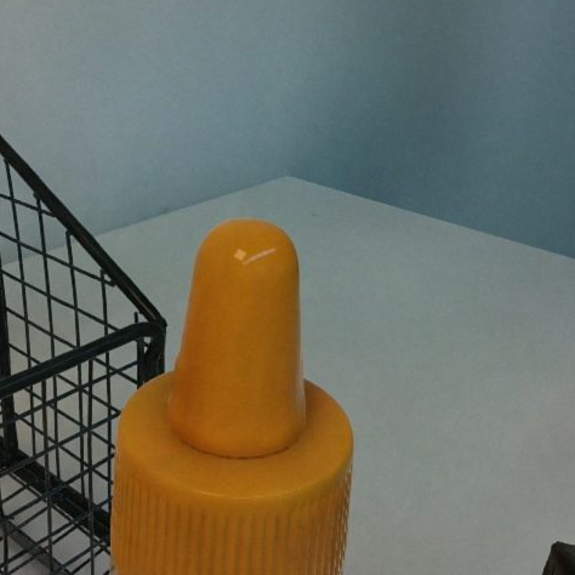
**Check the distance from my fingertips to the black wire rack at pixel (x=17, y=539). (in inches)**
around 7.7 in

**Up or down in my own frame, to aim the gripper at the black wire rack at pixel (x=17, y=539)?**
down

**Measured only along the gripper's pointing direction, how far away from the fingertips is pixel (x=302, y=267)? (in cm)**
around 42.2 cm

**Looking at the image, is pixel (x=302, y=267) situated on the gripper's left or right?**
right

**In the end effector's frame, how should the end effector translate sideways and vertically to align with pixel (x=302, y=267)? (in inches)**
1.1 in to the right, then 2.1 in down

